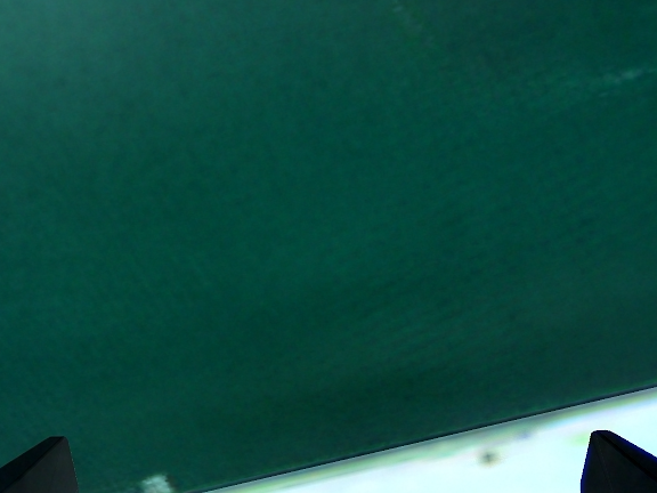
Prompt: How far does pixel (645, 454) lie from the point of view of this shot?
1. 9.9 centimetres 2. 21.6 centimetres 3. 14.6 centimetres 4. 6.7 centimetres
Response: 1

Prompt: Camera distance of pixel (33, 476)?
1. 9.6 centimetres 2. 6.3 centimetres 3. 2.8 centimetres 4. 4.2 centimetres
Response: 1

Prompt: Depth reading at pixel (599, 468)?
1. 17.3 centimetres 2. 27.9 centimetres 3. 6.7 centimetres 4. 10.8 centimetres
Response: 4

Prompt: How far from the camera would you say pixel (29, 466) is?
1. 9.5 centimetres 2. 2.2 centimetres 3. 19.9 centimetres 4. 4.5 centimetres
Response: 1

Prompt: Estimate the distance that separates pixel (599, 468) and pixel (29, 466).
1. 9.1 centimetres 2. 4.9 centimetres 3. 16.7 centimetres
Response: 1

